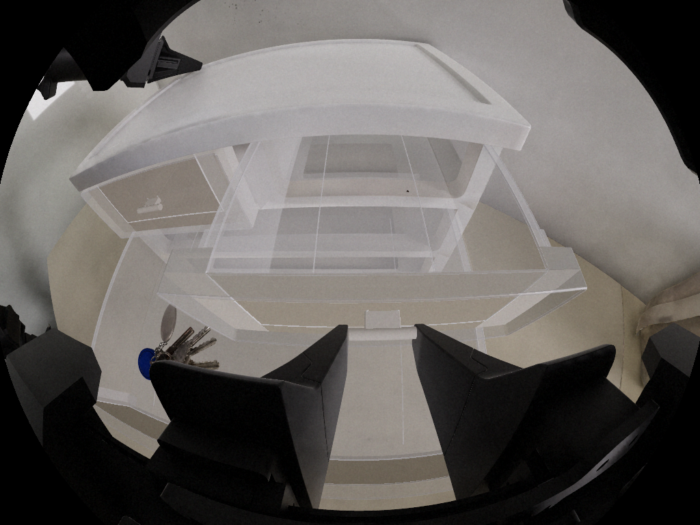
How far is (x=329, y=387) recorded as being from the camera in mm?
61

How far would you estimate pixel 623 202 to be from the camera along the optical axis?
202 millimetres

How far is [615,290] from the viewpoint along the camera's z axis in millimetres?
279

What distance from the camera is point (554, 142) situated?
9.05 inches

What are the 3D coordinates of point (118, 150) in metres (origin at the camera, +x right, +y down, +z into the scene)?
(-0.160, -0.078, 0.105)

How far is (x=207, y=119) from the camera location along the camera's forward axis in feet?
0.332

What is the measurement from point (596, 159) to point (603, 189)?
53 mm

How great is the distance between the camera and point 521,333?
0.264 m

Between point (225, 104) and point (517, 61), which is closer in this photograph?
point (225, 104)

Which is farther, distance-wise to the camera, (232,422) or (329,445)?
(329,445)

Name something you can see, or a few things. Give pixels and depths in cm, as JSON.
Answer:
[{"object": "keys", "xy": [182, 348], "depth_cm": 17.7}]

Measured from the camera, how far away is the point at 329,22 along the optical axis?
247 millimetres

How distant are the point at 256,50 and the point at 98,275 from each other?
0.519m

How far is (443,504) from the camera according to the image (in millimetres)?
27

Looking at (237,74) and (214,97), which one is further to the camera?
(237,74)

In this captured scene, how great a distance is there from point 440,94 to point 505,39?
22.3cm

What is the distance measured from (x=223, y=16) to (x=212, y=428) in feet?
2.024

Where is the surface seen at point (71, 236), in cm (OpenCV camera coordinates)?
(-84.8, -7.8, 40.0)
